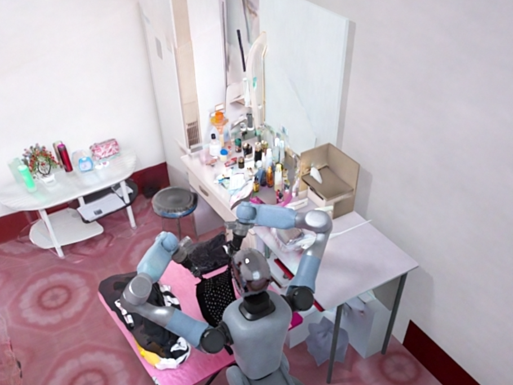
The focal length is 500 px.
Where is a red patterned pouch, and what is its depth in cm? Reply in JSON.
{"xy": [105, 147], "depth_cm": 378.7}
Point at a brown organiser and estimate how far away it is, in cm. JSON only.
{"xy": [333, 179], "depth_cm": 274.1}
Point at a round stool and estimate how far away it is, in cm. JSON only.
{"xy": [162, 203], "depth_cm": 349.7}
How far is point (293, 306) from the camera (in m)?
2.051
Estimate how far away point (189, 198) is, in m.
3.531
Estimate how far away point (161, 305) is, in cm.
250.3
